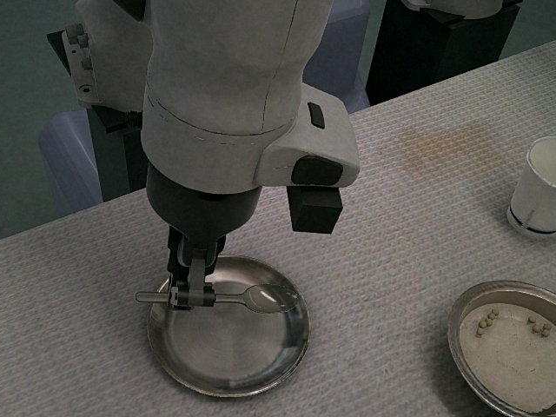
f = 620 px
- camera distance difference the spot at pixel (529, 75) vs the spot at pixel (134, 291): 27.7 cm
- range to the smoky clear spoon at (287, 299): 52.9 cm
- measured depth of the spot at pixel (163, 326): 53.2 cm
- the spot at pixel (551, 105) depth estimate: 79.3 cm
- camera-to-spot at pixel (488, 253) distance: 62.4 cm
